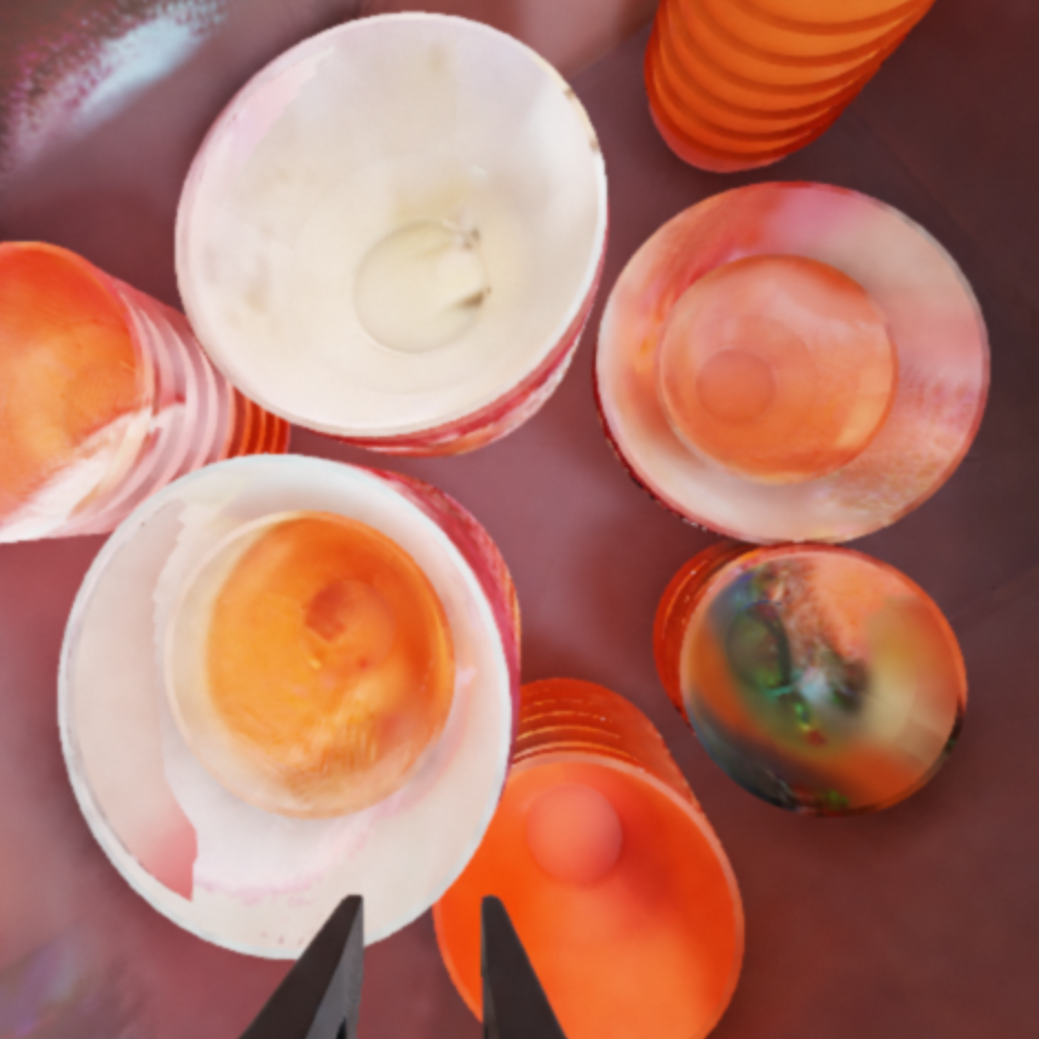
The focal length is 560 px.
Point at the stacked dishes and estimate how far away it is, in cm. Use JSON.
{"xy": [317, 304], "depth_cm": 26.4}
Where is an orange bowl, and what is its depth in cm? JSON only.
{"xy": [1, 364], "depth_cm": 23.9}
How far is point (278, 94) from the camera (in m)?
0.23
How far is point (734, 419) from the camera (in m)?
0.31
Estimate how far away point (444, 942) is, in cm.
20.5
